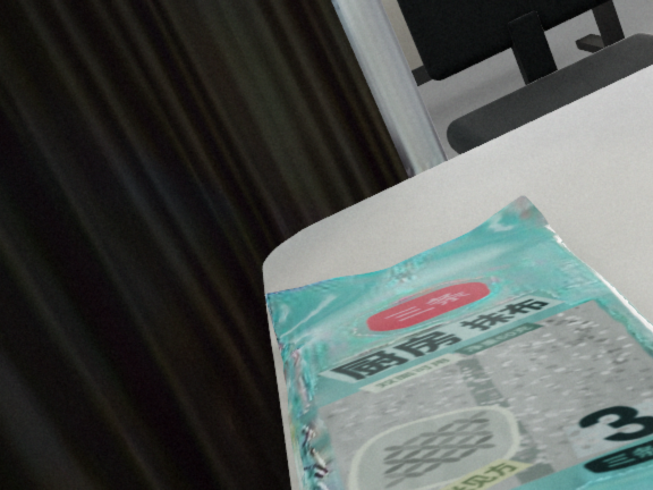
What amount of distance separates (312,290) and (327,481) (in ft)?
0.598

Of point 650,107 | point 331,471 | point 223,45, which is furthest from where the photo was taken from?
point 223,45

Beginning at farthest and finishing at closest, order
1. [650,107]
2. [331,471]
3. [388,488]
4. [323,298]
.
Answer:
[650,107], [323,298], [331,471], [388,488]

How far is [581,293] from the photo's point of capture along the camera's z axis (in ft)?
1.462

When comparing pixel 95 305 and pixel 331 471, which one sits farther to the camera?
pixel 95 305

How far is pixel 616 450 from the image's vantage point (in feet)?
1.079

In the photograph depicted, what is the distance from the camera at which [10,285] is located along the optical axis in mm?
651

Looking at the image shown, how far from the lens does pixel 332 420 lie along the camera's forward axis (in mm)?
428

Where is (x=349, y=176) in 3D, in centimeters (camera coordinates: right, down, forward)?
(2.0, -5.8, 79.8)

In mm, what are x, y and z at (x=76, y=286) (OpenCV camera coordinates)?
(-177, 29, 674)

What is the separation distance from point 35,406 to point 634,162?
43.7 cm

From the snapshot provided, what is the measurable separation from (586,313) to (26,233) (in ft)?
1.302

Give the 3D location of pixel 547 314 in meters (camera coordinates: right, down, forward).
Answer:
(0.103, 0.032, 0.439)

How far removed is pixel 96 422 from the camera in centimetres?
68.8

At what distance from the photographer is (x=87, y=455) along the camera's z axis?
2.250 feet

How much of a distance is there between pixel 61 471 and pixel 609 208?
41.7 cm

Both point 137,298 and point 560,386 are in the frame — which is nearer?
point 560,386

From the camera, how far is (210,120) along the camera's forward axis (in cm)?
72.5

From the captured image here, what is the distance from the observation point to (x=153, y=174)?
70.1 centimetres

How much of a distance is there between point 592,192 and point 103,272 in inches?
13.49

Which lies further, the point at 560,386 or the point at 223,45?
the point at 223,45

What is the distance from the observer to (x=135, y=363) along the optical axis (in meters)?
0.698

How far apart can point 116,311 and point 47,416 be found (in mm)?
87
